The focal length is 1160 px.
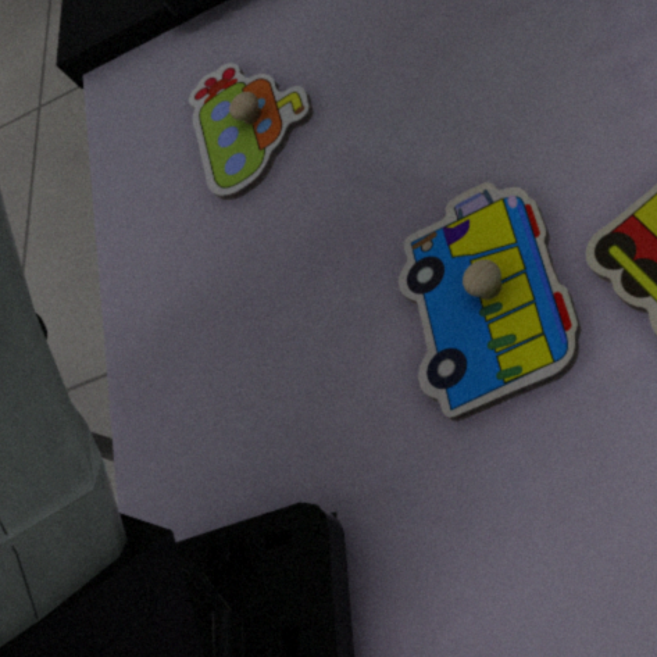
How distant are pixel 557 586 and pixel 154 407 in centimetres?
17.7

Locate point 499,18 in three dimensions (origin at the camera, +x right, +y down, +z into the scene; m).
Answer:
(0.064, -0.117, 0.435)

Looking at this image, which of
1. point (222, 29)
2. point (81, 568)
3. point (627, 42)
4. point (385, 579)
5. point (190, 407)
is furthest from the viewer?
point (222, 29)

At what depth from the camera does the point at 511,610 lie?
32.2 centimetres

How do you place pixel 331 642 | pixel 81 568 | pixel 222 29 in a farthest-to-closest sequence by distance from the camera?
1. pixel 222 29
2. pixel 331 642
3. pixel 81 568

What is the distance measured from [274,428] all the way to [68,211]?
1473 mm

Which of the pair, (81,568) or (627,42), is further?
(627,42)

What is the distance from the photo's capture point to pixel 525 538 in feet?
1.083

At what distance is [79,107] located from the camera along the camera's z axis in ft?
6.316

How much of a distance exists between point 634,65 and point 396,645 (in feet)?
0.680

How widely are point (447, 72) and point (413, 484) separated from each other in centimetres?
16.5

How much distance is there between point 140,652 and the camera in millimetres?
220

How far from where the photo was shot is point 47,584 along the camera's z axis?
20.4 centimetres

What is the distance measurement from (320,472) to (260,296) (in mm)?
82

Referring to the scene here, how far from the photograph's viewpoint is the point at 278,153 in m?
0.463

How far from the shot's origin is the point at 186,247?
46.6 centimetres

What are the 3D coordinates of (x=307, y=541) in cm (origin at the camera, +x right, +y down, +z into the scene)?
(-0.6, 6.3, 34.3)

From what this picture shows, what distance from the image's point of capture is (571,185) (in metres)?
0.381

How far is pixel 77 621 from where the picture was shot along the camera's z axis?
0.207 m

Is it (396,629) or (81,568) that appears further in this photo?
(396,629)

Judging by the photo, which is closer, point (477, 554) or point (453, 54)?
point (477, 554)

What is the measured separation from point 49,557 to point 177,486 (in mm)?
205

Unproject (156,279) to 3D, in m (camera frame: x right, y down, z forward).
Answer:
(-0.069, -0.019, 0.466)
